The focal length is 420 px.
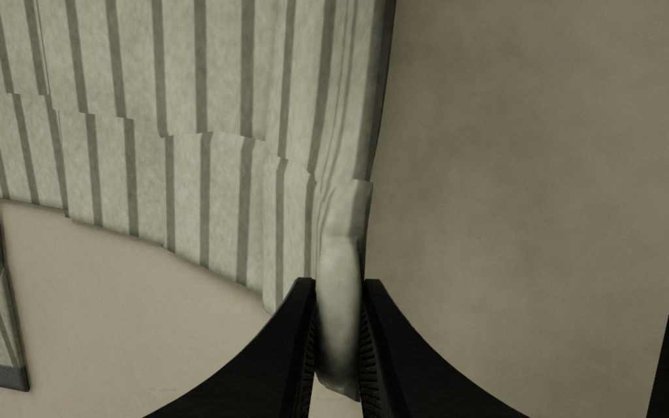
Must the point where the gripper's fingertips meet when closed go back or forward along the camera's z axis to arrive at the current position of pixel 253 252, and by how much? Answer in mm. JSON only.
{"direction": "forward", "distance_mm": 71}

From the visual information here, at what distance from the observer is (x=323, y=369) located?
111 millimetres

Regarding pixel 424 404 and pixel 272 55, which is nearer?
pixel 424 404

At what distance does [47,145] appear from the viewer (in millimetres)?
243

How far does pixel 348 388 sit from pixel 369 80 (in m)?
0.097

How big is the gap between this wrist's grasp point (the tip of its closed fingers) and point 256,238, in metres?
0.079

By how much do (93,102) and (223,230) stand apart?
101 millimetres

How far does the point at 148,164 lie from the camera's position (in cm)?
22.1

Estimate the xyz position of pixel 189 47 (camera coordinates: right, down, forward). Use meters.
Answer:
(-0.065, -0.073, 0.191)

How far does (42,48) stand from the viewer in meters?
0.225

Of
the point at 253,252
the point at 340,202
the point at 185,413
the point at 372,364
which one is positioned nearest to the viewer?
the point at 185,413

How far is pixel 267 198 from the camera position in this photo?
7.06 inches

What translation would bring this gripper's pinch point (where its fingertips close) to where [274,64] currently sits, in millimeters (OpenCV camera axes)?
(-25, -88, 46)

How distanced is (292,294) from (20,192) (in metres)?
0.241

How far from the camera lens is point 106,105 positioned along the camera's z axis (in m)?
0.220

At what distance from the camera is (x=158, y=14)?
0.195 meters

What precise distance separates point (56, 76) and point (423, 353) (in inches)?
9.48

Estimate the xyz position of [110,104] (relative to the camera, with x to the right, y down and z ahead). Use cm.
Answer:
(-11.6, -5.4, 21.9)

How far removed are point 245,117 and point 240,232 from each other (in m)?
0.053

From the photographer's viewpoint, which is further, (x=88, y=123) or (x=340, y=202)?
(x=88, y=123)

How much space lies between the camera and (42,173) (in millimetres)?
251

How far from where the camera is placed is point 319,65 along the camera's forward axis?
0.146 meters

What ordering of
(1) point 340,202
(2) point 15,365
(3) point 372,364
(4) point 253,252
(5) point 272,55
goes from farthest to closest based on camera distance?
(2) point 15,365
(4) point 253,252
(5) point 272,55
(1) point 340,202
(3) point 372,364

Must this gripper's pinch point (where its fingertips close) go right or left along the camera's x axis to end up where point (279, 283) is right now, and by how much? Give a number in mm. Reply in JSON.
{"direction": "left", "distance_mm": 24}

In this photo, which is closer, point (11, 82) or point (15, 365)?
point (11, 82)

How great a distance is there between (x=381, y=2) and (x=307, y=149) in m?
0.054

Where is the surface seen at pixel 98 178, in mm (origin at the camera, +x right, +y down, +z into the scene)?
(-132, -17, 236)
